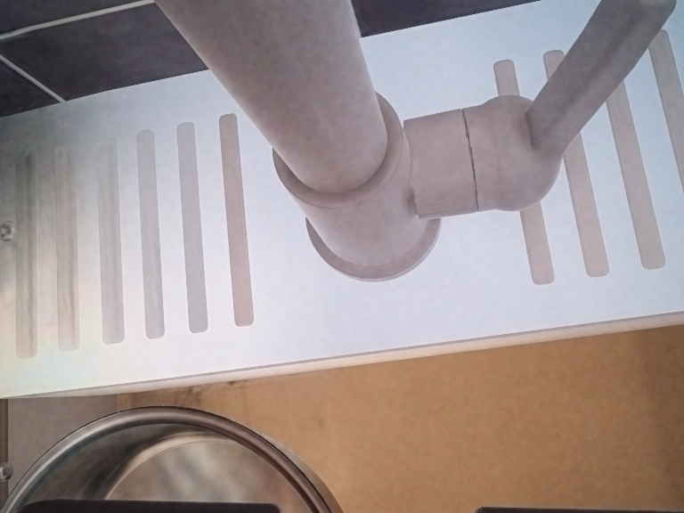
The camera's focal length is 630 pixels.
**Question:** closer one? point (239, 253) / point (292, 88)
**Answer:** point (292, 88)

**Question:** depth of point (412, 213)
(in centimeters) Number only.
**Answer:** 19

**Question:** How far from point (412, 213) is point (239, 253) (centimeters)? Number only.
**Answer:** 8

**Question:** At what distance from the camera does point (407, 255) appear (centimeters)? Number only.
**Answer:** 22

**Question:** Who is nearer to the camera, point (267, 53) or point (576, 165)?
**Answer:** point (267, 53)

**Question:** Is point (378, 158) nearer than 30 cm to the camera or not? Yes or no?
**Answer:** yes

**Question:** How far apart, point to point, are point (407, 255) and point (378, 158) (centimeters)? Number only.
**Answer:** 7

